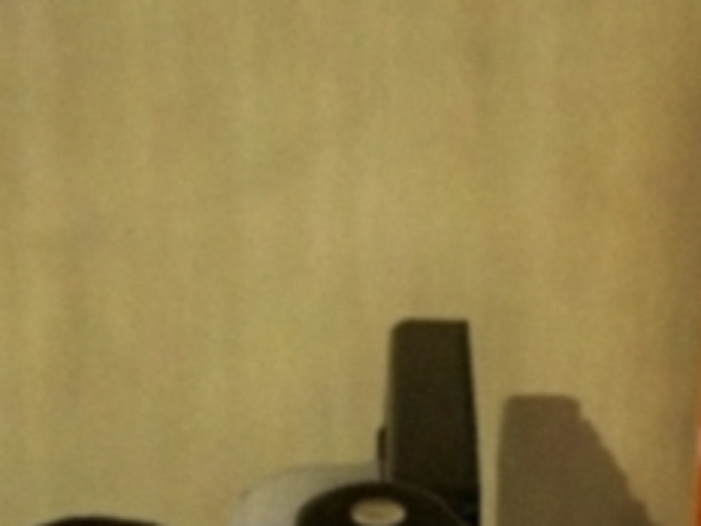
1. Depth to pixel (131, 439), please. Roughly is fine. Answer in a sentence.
The depth of pixel (131, 439) is 20 cm.
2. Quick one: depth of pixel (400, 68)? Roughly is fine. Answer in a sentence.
The distance between the lens and pixel (400, 68) is 18 cm.
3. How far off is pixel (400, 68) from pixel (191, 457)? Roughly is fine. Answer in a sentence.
The real-world distance between pixel (191, 457) and pixel (400, 68) is approximately 5 cm.
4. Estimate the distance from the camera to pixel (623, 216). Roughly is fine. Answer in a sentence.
The camera is separated from pixel (623, 216) by 18 cm.
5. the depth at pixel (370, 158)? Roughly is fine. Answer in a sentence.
Looking through the camera, pixel (370, 158) is about 18 cm away.
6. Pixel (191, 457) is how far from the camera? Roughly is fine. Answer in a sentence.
The camera's distance to pixel (191, 457) comes out to 20 cm.
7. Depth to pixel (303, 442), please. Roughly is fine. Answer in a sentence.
From the viewpoint of this photo, pixel (303, 442) is 20 cm away.
